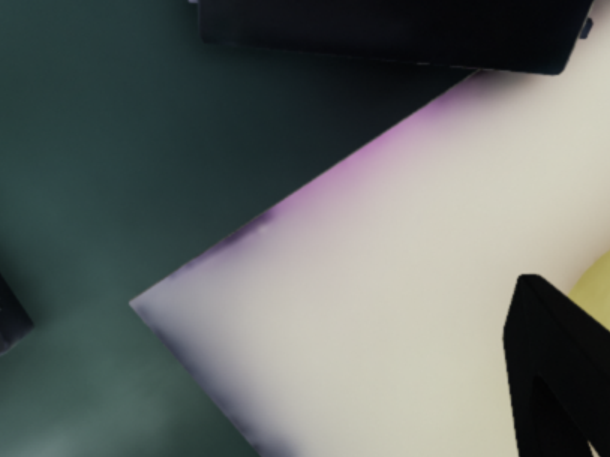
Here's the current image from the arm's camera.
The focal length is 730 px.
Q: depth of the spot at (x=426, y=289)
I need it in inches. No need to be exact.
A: Roughly 7 inches.
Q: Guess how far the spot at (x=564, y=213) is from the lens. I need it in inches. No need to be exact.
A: About 7 inches from the camera.
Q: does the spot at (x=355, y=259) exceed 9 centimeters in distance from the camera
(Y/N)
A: Y
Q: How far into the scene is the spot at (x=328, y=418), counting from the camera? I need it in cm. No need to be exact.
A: It's 19 centimeters away.
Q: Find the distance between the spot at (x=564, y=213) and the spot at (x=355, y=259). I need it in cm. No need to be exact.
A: Around 5 centimeters.
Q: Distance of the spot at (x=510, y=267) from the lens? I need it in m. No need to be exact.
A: The depth is 0.18 meters.
